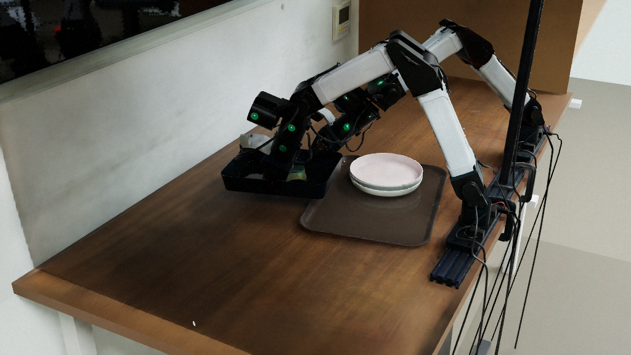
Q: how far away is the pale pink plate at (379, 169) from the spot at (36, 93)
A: Roughly 0.85 metres.
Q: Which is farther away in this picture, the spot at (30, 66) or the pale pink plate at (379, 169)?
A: The pale pink plate at (379, 169).
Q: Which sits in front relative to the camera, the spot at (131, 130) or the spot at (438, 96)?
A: The spot at (438, 96).
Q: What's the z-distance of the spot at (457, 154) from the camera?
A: Roughly 1.41 metres.
